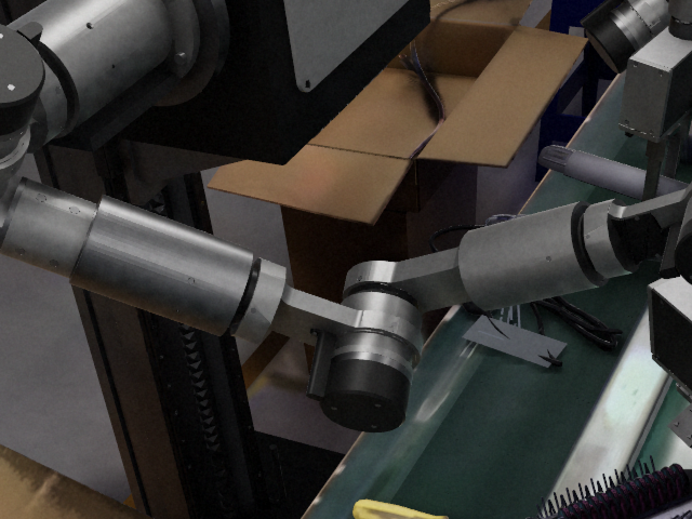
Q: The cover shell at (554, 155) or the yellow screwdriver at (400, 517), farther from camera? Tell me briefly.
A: the cover shell
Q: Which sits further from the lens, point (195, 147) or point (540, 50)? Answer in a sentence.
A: I think point (540, 50).
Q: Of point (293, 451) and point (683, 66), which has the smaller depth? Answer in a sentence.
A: The closer one is point (683, 66).
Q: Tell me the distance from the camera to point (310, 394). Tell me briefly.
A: 913 mm or so.
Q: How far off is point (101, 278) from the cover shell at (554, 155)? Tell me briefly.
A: Approximately 641 mm.
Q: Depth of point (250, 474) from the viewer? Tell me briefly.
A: About 1628 mm.
